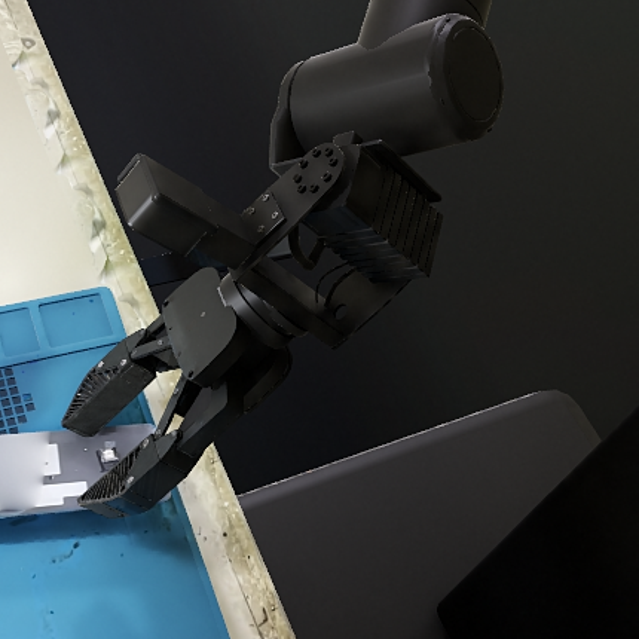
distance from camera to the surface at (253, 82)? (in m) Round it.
approximately 2.0 metres
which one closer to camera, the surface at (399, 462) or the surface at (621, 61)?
the surface at (399, 462)
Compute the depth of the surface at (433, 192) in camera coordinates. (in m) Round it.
approximately 0.6 metres
